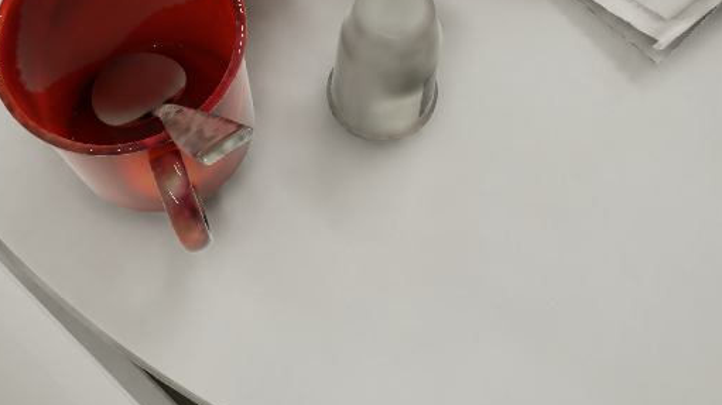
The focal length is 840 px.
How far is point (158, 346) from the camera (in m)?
0.32
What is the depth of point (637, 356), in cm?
31.3
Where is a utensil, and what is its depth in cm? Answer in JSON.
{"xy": [137, 81], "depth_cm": 35.0}
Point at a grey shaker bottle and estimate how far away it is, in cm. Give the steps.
Pixel: (389, 102)
Edges: (336, 47), (437, 70)
Size in pixels = sqrt((437 - 336)^2 + (70 - 47)^2) = 104 px
Physical size ≈ 3.9 cm
Distance from the camera = focal length * physical size / size in pixels = 840 * 3.9 / 104 = 31.5 cm
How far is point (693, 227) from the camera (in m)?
0.33
